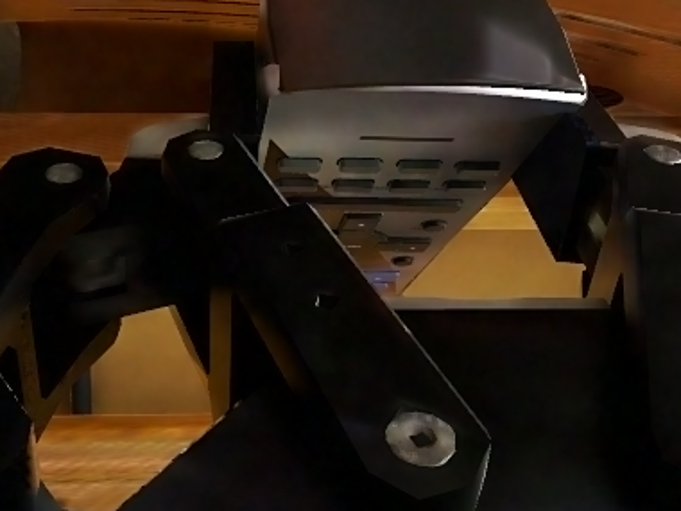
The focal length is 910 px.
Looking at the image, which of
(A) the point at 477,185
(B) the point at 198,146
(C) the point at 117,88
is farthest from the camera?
(C) the point at 117,88

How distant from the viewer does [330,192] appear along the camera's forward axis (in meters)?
0.17

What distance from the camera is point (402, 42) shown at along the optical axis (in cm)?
13.3

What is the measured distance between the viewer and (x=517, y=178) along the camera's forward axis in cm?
16.5

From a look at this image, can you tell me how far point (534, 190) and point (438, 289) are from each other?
0.955ft

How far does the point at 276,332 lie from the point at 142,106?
0.56 metres

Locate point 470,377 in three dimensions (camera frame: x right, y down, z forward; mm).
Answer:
(13, 12, 93)

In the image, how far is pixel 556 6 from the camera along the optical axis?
10.22 inches

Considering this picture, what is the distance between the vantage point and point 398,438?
7.6 cm

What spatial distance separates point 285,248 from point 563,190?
0.202 feet

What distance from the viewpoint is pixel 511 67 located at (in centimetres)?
13.4

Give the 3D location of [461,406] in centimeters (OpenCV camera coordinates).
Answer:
(1.0, 1.3, 8.0)

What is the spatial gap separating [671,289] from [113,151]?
0.27 m

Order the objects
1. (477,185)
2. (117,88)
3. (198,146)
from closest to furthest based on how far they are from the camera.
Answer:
(198,146) < (477,185) < (117,88)

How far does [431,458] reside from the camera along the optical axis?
7.5 centimetres

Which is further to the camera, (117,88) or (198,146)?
(117,88)

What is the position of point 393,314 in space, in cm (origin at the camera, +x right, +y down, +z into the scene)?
(0.5, 0.6, 8.9)

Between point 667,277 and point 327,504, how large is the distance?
44mm

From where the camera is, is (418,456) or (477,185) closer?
(418,456)

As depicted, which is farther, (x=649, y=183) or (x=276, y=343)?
(x=649, y=183)

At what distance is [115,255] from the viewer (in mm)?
119

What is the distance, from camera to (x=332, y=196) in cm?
17.5

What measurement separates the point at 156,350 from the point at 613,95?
233 millimetres
